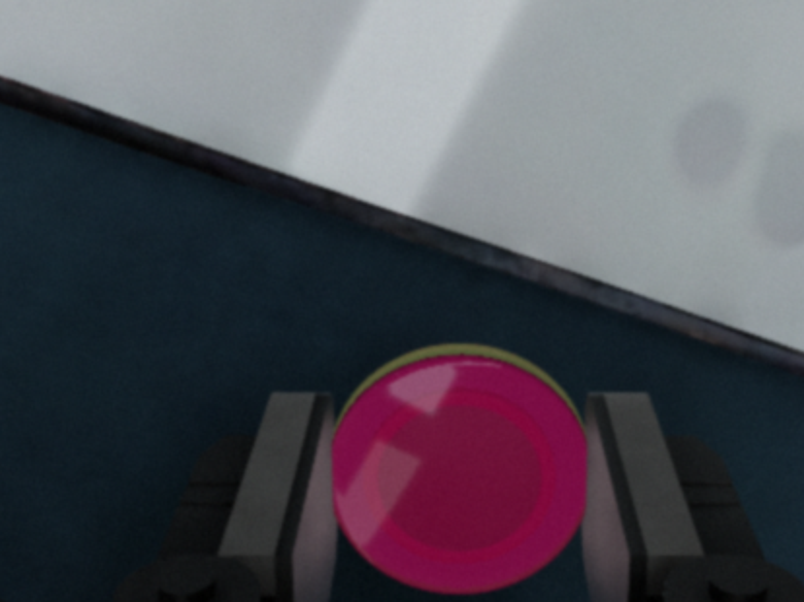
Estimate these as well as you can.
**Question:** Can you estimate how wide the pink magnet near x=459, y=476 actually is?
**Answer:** 2.9 cm

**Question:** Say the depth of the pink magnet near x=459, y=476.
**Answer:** 15.2 cm

